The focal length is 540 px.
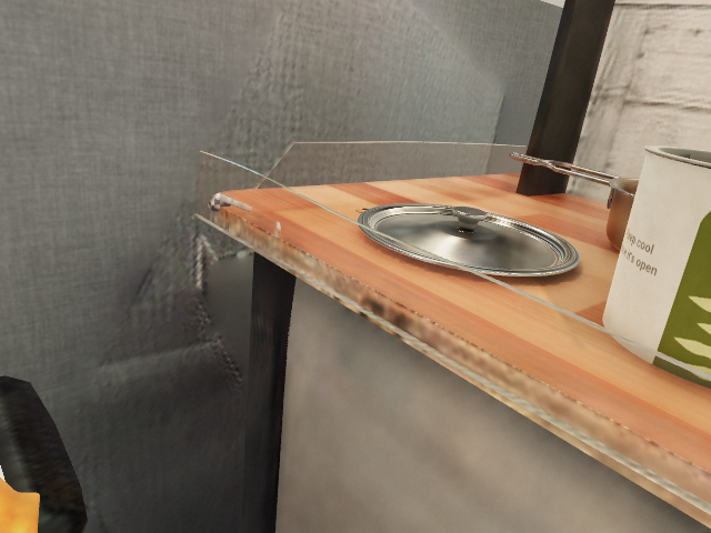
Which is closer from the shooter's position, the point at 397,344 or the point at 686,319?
the point at 686,319

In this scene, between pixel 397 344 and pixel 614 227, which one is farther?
pixel 614 227

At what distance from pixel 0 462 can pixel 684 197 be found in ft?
0.55

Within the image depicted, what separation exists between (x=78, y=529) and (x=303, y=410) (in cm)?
15.1

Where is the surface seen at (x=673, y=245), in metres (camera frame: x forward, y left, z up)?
(0.138, -0.082, 0.005)

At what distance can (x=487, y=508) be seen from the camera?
170mm

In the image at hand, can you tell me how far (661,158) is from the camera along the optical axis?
142mm

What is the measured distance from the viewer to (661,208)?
14.1 centimetres

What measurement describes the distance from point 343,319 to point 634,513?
0.382 ft

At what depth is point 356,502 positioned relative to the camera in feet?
0.74

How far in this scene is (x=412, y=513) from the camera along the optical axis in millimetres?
198

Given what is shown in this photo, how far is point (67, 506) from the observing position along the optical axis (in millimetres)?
103

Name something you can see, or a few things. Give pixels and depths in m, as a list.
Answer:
- silver container [620, 209]: 0.240 m

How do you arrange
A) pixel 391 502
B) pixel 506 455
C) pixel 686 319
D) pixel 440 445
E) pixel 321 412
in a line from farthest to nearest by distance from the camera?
pixel 321 412
pixel 391 502
pixel 440 445
pixel 506 455
pixel 686 319

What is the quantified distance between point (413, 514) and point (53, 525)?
0.13 metres

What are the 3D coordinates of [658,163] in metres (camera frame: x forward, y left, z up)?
(0.143, -0.081, 0.027)

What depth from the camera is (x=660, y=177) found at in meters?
0.14

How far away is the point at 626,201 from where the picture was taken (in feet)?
0.77
